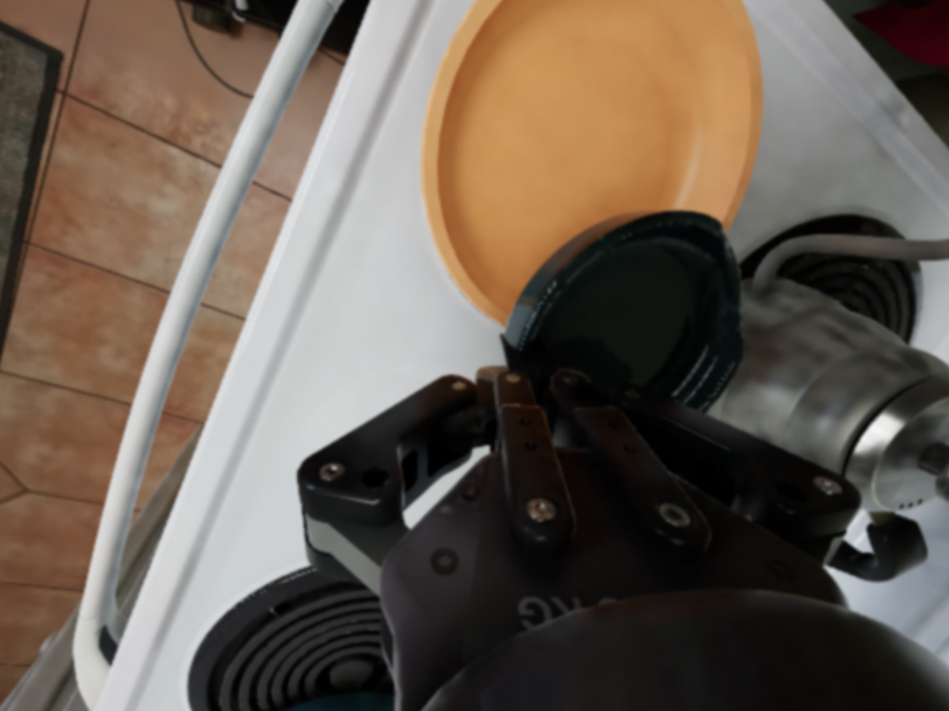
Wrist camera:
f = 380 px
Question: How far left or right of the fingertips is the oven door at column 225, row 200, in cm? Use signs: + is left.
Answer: 17.6

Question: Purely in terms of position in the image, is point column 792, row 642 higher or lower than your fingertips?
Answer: lower

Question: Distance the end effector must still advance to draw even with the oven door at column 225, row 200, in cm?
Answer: 11.0

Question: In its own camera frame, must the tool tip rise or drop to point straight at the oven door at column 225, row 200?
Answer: up

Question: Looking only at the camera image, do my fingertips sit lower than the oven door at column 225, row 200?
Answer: yes

